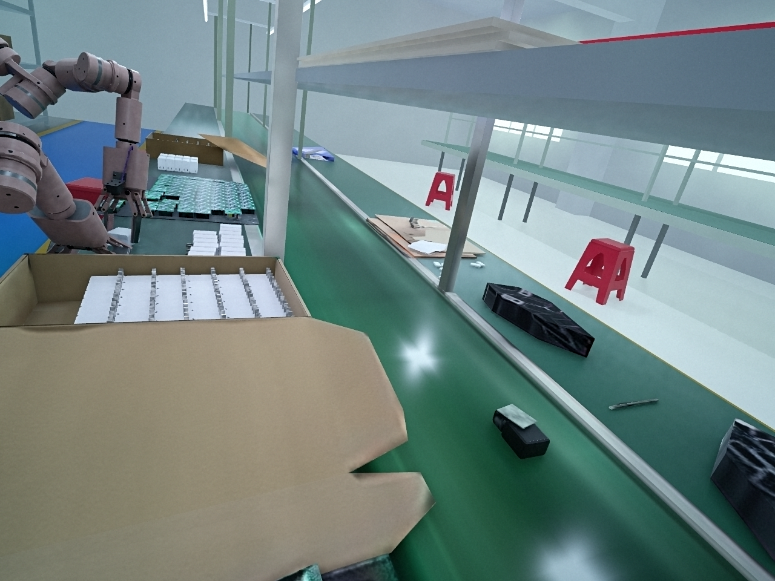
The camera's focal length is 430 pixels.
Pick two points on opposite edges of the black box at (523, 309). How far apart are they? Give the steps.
Actual span ≈ 27.2 cm
Edge pixels: (484, 290), (592, 344)
Span in the image = √((592 − 484)² + (344 − 290)²) = 121 px
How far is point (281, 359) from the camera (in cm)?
56.3
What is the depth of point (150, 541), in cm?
37.1
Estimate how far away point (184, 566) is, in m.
0.36
